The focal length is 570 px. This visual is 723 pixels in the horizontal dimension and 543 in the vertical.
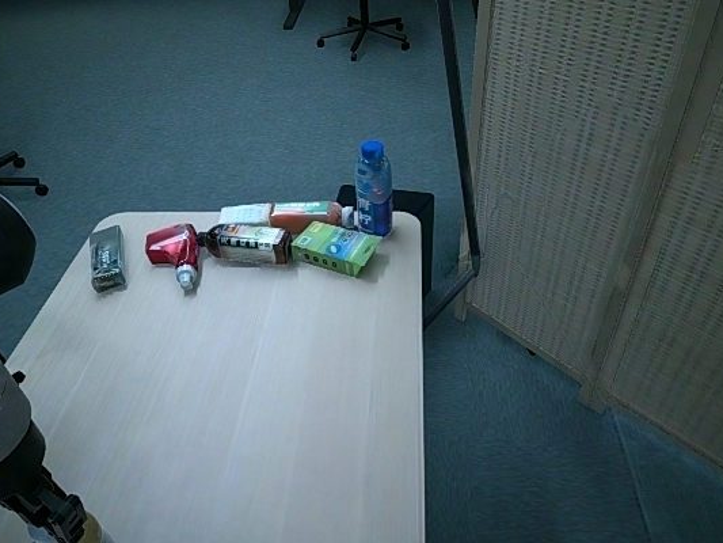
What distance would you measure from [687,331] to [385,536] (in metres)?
0.973

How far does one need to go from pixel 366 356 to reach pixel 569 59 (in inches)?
30.80

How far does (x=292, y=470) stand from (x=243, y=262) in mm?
465

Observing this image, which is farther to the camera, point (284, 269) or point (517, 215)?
point (517, 215)

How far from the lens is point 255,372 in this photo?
36.19 inches

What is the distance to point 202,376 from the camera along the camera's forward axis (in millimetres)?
919

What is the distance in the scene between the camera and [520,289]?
5.551 feet

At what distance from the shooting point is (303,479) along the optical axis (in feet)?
2.553

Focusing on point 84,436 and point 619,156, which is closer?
point 84,436

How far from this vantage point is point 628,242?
1.325 m

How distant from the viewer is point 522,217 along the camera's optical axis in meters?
1.546

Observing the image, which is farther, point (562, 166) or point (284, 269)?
point (562, 166)

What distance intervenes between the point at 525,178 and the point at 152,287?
3.087 ft

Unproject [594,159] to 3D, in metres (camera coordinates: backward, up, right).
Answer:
(-1.295, 0.250, 0.520)

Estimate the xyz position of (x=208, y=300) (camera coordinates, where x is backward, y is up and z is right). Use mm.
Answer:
(-1050, -54, -282)

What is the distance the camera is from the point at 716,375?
133.8 centimetres

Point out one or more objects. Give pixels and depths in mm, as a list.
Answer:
- light green box (330, 255): 1066 mm
- red bottle (178, 245): 1119 mm
- blue drink bottle (377, 189): 1073 mm
- rectangular box (111, 254): 1115 mm
- dark brown bottle (251, 240): 1082 mm

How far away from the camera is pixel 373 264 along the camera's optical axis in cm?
110.0
